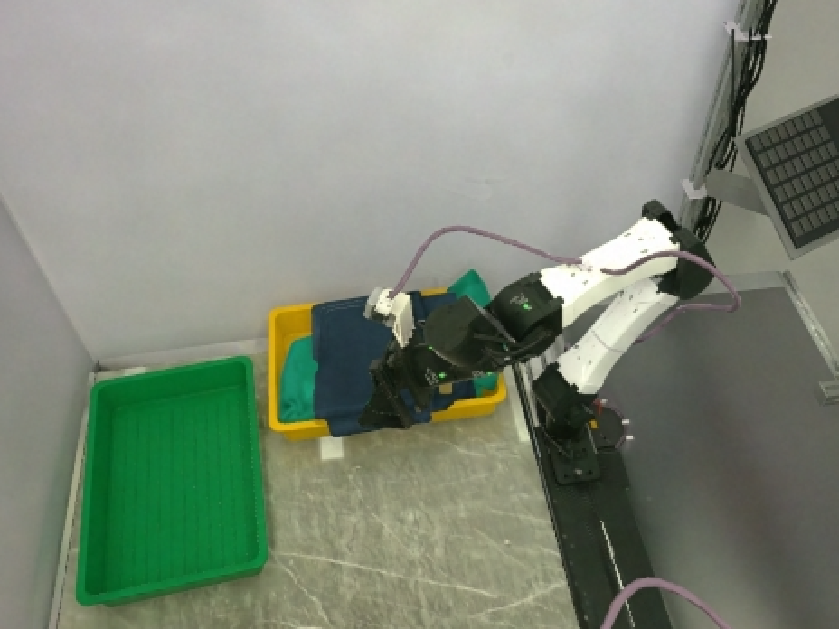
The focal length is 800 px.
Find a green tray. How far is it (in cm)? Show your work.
Position in the image: (154, 488)
Opposite edges: (83, 489), (262, 474)
Apparent size = sqrt((262 - 83)^2 + (489 - 474)^2) = 180 px
True size: about 25.6 cm
Distance from the camera = focal length * true size / apparent size = 800 * 25.6 / 180 = 113.8 cm
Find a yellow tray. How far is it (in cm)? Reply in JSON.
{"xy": [288, 320], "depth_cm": 139.7}
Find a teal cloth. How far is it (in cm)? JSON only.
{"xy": [304, 366], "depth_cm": 130.4}
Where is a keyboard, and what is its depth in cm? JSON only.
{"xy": [805, 159], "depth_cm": 119.2}
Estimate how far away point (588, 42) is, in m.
1.108
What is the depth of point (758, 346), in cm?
142.5
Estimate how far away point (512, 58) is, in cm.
110.7
